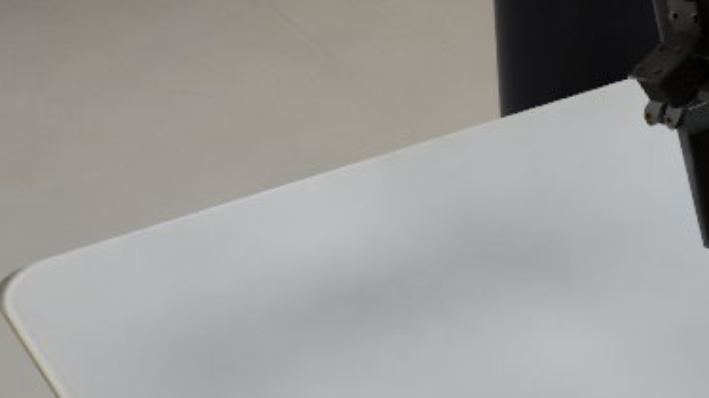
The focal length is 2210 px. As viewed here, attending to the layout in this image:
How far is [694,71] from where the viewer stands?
1.08 metres

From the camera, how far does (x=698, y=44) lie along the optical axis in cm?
107.7

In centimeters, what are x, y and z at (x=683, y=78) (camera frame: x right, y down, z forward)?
(16.1, -5.9, 107.8)

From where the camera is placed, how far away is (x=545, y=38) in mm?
1803

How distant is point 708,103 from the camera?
1.15 m

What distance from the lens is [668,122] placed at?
3.772 ft

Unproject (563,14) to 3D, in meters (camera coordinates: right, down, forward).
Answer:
(0.169, -0.150, 1.782)

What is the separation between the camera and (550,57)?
5.936 ft

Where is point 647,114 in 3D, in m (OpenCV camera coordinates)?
(0.155, -0.045, 1.167)

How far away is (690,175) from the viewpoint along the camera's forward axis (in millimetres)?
1155

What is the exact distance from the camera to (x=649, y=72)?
108.2 cm

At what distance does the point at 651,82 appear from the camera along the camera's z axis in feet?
3.53
